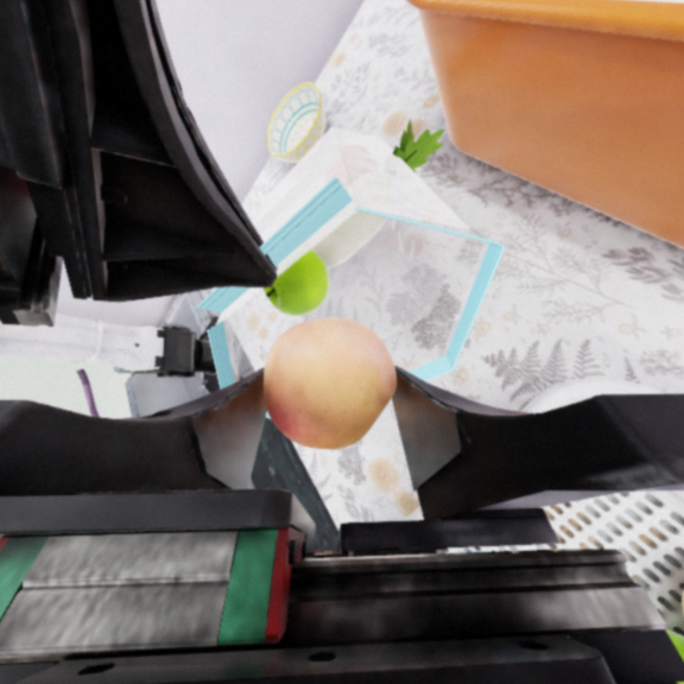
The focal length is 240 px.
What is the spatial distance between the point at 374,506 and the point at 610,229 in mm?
396

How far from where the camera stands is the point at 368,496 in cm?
31.3

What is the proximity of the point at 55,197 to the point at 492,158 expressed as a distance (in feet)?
1.173

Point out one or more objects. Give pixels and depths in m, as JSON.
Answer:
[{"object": "pink orange peach", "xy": [353, 379], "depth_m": 0.105}]

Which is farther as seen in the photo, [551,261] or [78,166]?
[551,261]

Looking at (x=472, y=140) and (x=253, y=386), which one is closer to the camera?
(x=253, y=386)

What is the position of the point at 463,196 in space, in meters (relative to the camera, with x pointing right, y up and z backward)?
(0.154, 0.182, -0.302)

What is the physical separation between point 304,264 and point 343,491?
12.12 inches

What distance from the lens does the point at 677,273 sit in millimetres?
203

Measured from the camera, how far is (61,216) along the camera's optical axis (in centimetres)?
6.5

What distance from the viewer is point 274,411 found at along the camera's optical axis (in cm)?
11.4

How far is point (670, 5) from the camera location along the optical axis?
0.103m

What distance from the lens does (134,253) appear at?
0.087 metres

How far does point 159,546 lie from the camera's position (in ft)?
0.077

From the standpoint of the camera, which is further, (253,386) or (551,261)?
(551,261)

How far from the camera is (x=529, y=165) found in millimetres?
238

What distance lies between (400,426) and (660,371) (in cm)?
24.9

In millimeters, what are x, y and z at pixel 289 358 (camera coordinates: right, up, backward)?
(-25, -8, -113)
